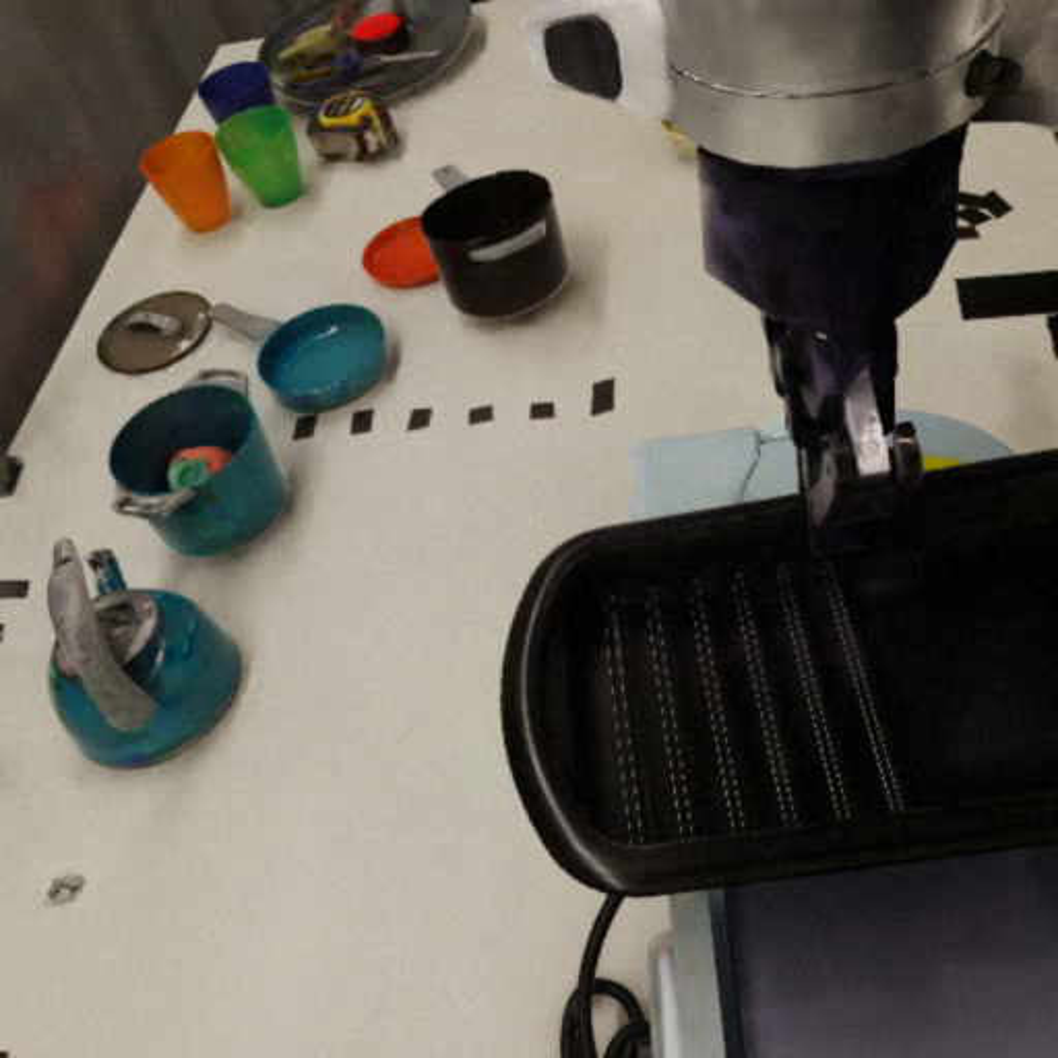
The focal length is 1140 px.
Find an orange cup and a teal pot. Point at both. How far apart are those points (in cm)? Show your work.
Orange cup: pixel (203, 178), depth ≈ 111.3 cm
Teal pot: pixel (170, 418), depth ≈ 88.4 cm
Gap across the image ≈ 25.9 cm
Depth gap = 111.3 − 88.4 = 22.9 cm
Distance = √(gap across the image² + depth gap²) = √(25.9² + 22.9²) = 34.6 cm
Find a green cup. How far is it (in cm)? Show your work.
Location: (269, 170)
Edges: (247, 109), (272, 208)
Apparent span = √((272 − 247)² + (208 − 109)²) = 102 px
Physical span ≈ 10.0 cm
Distance from the camera = focal length × physical span ÷ apparent span = 1140 × 10.0 ÷ 102 = 111.8 cm
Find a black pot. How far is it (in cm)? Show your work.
Location: (523, 249)
Edges: (430, 252), (559, 221)
Apparent span = √((559 − 430)² + (252 − 221)²) = 133 px
Physical span ≈ 10.9 cm
Distance from the camera = focal length × physical span ÷ apparent span = 1140 × 10.9 ÷ 133 = 93.4 cm
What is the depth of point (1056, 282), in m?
0.869
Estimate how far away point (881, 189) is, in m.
0.297
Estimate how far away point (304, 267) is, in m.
1.089
